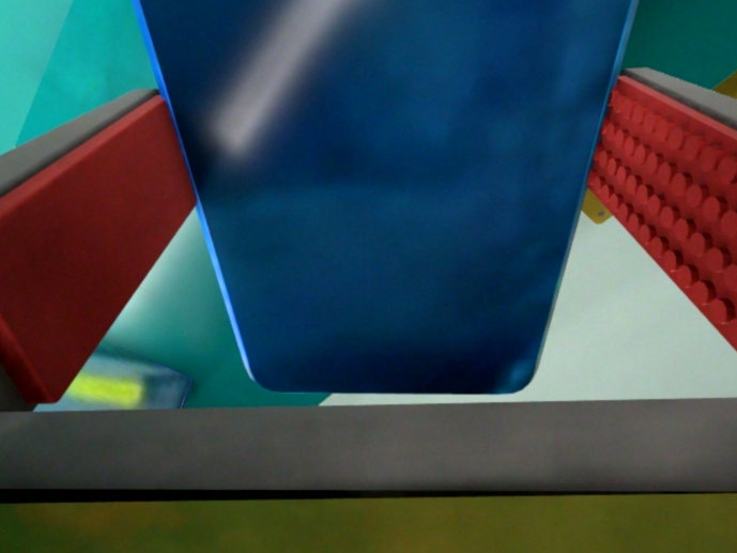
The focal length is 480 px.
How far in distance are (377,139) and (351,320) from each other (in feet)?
0.154

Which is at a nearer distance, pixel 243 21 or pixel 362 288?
pixel 243 21

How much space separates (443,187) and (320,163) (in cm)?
2.5

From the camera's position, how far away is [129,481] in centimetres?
2.2

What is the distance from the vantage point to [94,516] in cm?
2.0

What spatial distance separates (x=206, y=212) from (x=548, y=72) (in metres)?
0.070

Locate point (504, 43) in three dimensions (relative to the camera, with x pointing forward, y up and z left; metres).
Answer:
(0.078, 0.038, -0.022)

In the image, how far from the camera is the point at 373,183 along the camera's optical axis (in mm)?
94

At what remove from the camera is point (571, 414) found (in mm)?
24

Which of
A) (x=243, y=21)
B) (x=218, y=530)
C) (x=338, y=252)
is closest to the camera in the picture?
(x=218, y=530)

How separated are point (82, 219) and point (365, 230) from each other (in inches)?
2.14

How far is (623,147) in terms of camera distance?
8.2 cm

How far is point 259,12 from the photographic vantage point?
0.076m

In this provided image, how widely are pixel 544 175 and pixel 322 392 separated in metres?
0.083

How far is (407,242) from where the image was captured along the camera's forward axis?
0.103 m

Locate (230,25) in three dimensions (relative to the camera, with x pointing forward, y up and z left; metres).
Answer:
(0.077, 0.041, 0.022)

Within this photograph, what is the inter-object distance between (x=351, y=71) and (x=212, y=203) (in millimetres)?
39

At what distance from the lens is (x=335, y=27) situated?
7.7 cm

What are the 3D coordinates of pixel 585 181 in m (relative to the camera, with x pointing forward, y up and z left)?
(0.095, 0.019, -0.043)

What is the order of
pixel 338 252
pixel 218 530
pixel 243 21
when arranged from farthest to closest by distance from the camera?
pixel 338 252, pixel 243 21, pixel 218 530

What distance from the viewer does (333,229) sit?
10.1 centimetres

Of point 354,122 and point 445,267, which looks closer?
point 354,122

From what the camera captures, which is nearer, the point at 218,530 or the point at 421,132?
the point at 218,530
